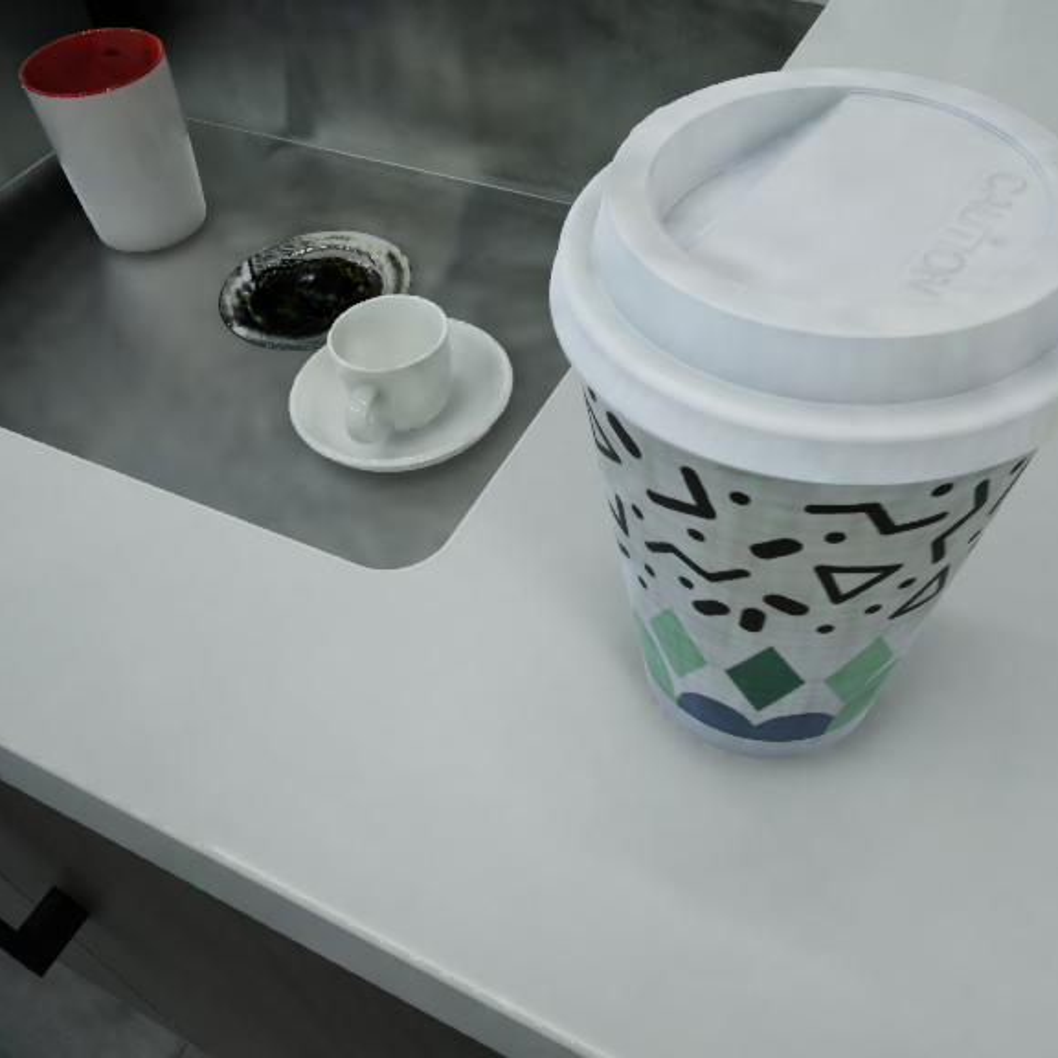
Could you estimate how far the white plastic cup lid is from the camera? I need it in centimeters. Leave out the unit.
14.0
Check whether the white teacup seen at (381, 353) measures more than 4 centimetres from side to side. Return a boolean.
True
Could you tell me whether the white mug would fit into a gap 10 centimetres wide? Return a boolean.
True
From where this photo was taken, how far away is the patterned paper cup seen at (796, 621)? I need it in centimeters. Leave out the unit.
18.5
